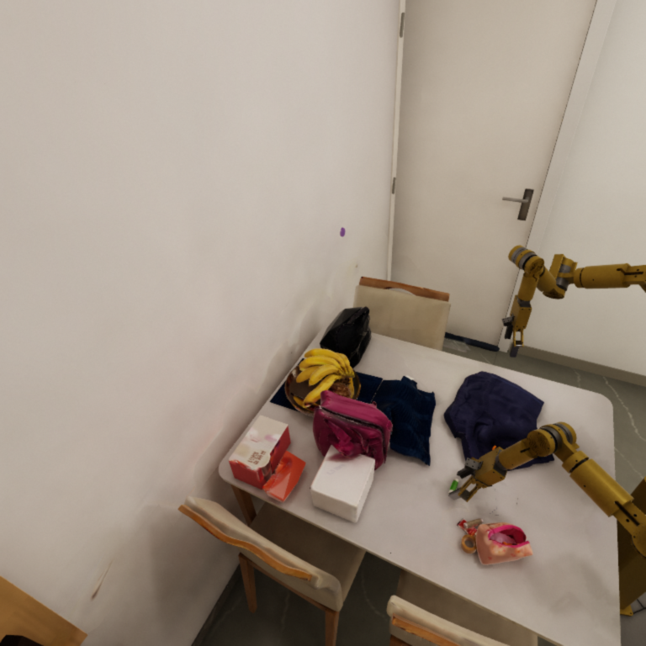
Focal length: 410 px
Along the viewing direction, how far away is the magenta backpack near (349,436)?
1.28 m
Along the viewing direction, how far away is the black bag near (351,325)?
1.68 m
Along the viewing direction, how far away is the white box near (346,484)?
1.21 m
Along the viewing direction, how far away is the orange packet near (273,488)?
1.27 m
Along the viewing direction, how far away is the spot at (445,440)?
1.43 m
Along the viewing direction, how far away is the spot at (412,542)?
1.18 m
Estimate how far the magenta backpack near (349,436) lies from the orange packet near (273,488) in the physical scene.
0.29 m
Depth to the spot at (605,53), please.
1.76 m
